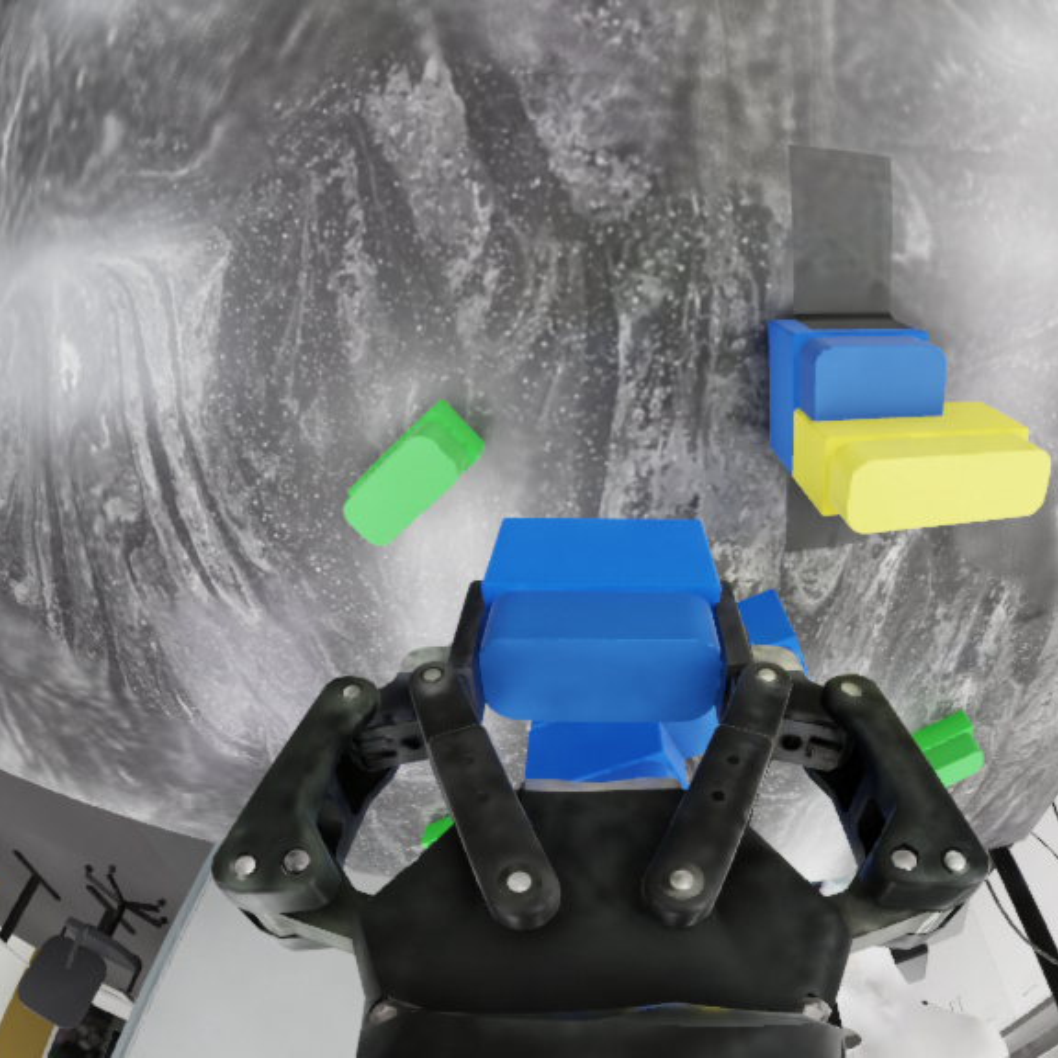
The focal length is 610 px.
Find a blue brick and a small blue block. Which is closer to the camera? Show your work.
Blue brick: at (832, 362), depth ≈ 21.4 cm
Small blue block: at (645, 654), depth ≈ 14.2 cm
Depths: 14.2 < 21.4
Closer to the camera: small blue block
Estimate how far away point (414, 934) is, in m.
0.08
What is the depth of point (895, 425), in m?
0.21
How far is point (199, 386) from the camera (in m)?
0.27
